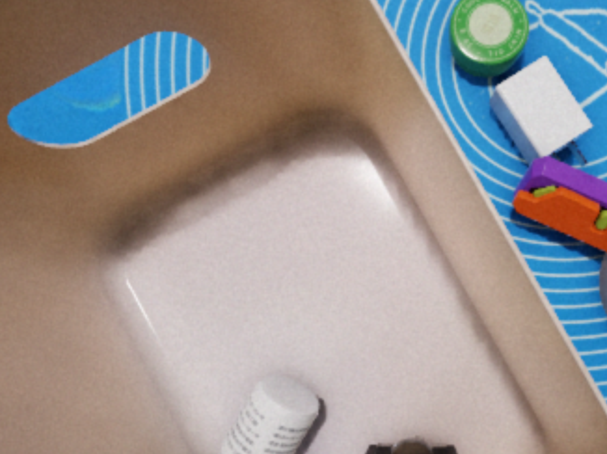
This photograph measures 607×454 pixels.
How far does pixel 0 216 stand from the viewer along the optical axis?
209 millimetres

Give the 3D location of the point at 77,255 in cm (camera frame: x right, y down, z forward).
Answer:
(-10.8, 1.9, 23.9)

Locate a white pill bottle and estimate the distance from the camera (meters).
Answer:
[291,406], 0.181 meters

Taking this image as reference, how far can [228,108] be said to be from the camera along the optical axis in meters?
0.205

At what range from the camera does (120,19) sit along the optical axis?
15.5cm

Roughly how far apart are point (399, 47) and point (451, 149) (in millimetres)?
32

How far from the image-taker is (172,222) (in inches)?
9.90

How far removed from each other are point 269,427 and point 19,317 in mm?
119

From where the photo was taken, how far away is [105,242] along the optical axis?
0.252 meters

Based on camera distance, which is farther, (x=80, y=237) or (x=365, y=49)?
(x=80, y=237)

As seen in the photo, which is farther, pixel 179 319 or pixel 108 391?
pixel 179 319

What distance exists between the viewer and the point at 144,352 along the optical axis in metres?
0.238

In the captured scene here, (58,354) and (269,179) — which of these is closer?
(58,354)

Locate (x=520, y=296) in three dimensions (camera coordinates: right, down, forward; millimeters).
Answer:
(69, 22, 94)

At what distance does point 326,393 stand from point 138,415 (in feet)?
0.307

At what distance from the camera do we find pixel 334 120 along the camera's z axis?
0.224 meters

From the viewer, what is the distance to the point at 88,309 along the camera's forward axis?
0.230m

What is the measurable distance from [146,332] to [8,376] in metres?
0.067
